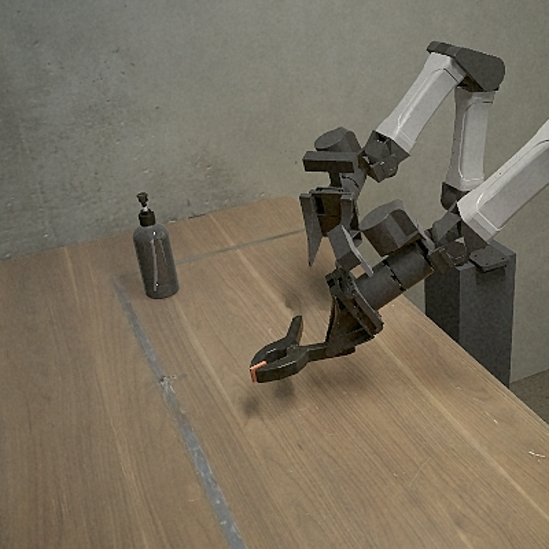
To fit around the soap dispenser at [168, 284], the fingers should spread 0.2 feet.
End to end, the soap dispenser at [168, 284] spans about 0.5 feet.
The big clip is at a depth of 3.6 feet.
